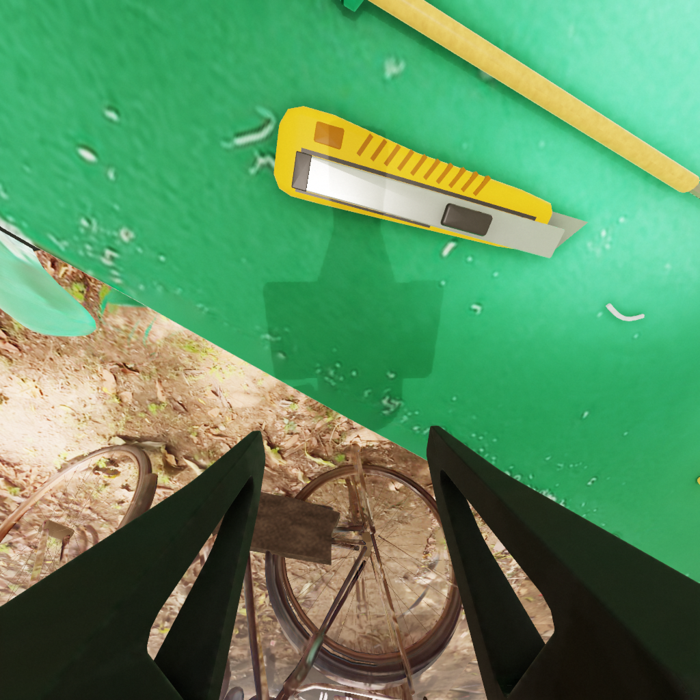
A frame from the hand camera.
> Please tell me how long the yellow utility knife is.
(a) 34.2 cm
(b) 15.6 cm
(b) 15.6 cm
